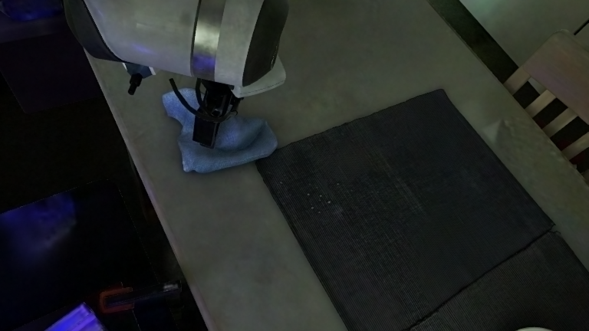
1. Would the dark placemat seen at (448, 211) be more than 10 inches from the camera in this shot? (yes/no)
yes
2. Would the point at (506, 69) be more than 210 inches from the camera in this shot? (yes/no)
no
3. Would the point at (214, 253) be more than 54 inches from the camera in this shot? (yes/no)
no
